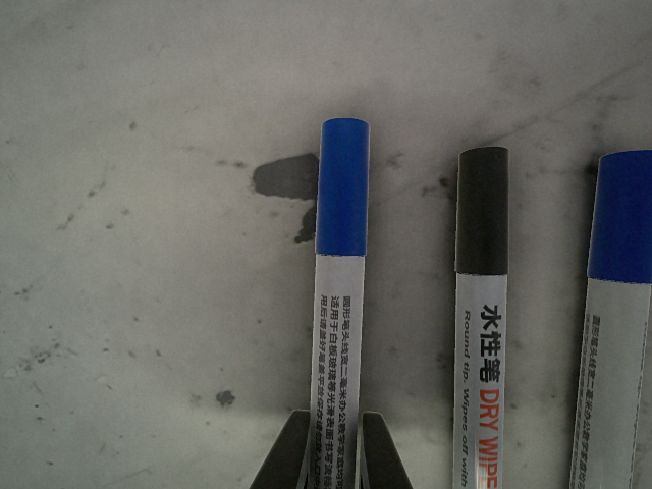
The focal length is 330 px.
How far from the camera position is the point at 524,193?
0.099 metres

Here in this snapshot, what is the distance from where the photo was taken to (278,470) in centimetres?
6.6

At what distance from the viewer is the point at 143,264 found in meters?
0.109

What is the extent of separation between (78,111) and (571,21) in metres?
0.156

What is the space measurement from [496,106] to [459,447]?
0.330 ft

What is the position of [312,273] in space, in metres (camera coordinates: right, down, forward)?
(-0.004, 0.009, 0.105)

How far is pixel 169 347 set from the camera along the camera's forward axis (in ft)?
0.359

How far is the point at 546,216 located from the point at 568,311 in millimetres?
30

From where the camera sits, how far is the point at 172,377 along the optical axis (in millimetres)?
110

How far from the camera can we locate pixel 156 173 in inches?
4.22

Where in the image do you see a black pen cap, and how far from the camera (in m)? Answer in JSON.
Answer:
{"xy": [488, 203], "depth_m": 0.086}

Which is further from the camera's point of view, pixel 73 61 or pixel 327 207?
pixel 73 61

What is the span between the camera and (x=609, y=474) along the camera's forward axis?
8.7cm

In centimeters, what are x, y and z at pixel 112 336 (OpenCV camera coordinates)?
(-7.3, 3.1, 11.1)

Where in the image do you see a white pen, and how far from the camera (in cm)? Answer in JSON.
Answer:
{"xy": [483, 369], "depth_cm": 8.8}

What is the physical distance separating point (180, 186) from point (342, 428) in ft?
0.285

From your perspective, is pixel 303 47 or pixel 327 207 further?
pixel 303 47

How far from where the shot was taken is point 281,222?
10.5cm
